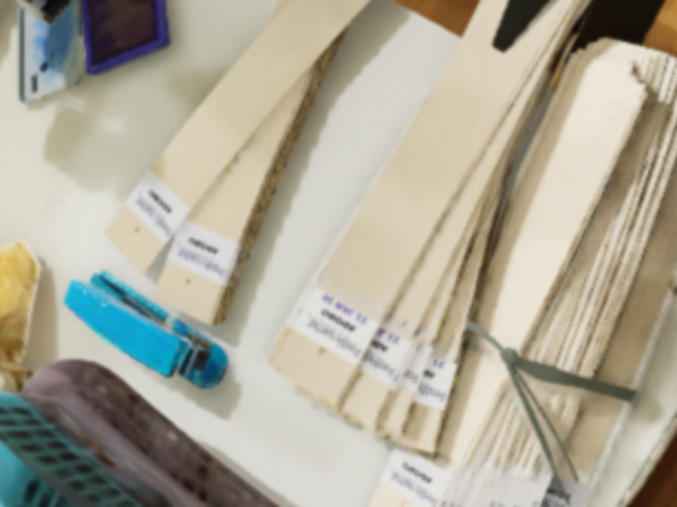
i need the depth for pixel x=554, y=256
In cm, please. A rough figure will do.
39 cm
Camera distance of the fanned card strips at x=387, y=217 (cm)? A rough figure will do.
41 cm
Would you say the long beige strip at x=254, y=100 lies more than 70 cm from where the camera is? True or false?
false
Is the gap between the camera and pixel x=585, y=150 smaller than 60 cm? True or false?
true
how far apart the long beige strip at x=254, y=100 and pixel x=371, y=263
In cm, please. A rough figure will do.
14 cm
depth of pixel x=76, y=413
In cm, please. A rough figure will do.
39 cm
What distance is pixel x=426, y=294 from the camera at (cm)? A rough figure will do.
40 cm
